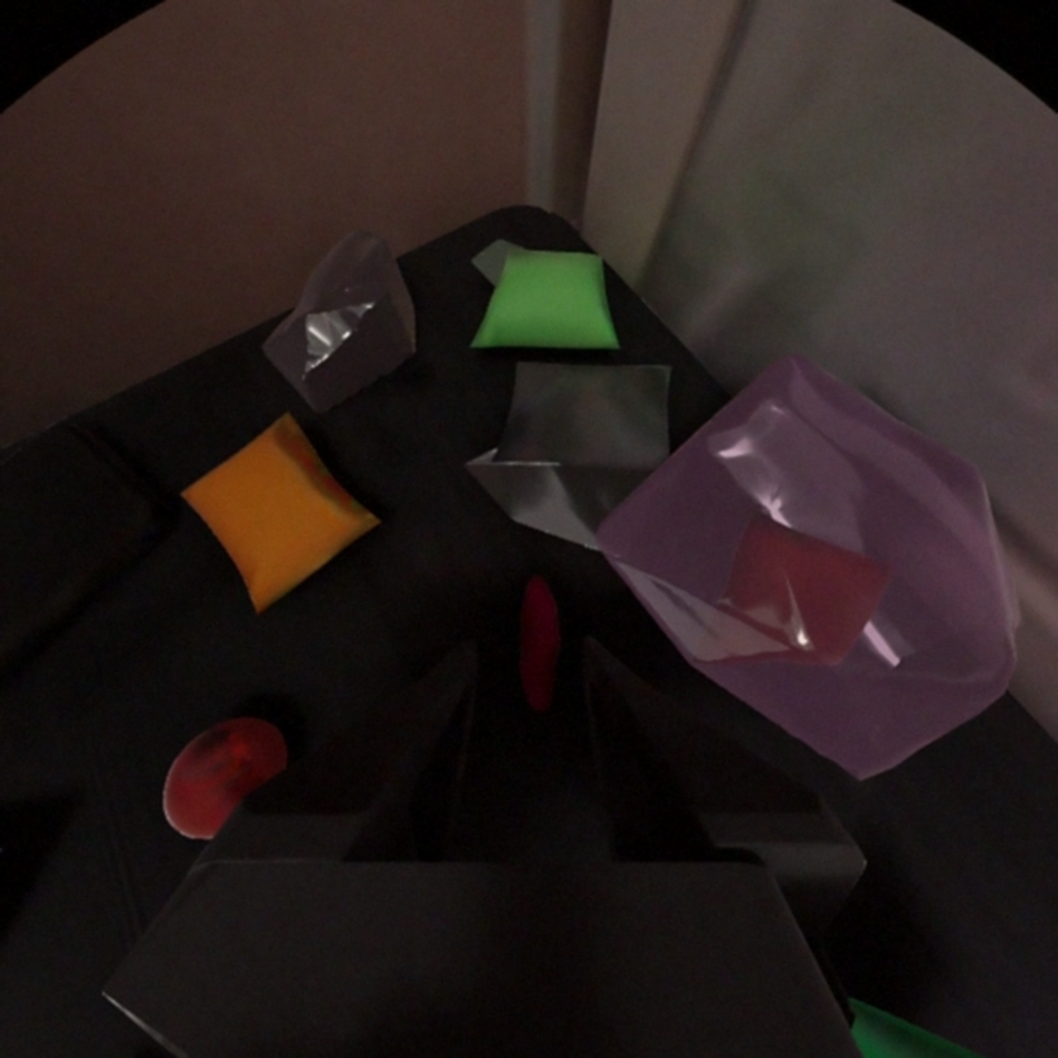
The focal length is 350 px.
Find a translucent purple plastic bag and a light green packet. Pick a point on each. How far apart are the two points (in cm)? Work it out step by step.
Translucent purple plastic bag: at (898, 627), depth: about 10.1 cm
Light green packet: at (529, 288), depth: about 15.4 cm
Offset across the image: about 17.2 cm
Depth offset = 15.4 - 10.1 = 5.3 cm
Distance = sqrt(offset across the image^2 + depth offset^2) = sqrt(17.2^2 + 5.3^2) = 18.0 cm
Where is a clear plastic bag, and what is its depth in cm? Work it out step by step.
Location: (371, 321)
Opposite edges: (286, 376), (401, 276)
Apparent span = sqrt((401 - 286)^2 + (376 - 276)^2) = 152 px
True span: about 6.9 cm
Distance from the camera = focal length * true span / apparent span = 350 * 6.9 / 152 = 15.9 cm
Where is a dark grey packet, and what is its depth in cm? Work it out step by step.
Location: (564, 488)
Opposite edges: (532, 527), (616, 367)
Apparent span = sqrt((616 - 532)^2 + (527 - 367)^2) = 181 px
True span: about 8.4 cm
Distance from the camera = focal length * true span / apparent span = 350 * 8.4 / 181 = 16.2 cm
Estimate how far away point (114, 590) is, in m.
0.150
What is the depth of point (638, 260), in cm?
17.5
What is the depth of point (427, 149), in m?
0.168
